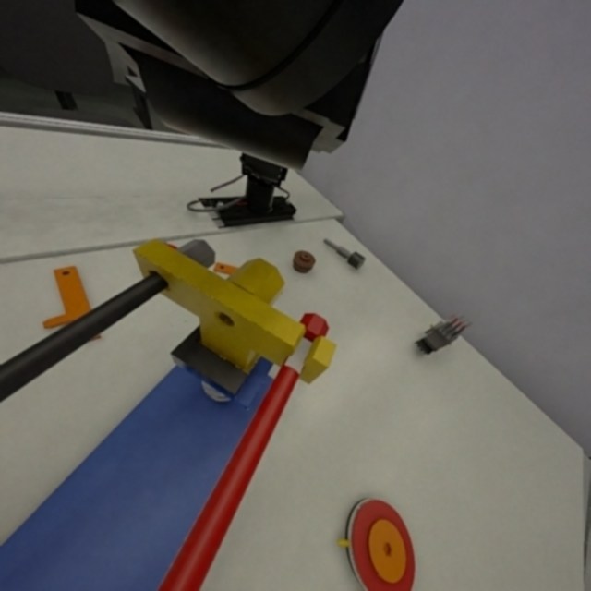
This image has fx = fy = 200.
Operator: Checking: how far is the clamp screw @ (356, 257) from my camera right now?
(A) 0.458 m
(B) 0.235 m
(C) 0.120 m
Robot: (A)
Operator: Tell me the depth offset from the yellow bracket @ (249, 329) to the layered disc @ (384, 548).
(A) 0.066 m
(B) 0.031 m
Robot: (A)
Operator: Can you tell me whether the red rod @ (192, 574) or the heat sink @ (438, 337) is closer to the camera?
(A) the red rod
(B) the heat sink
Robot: (A)
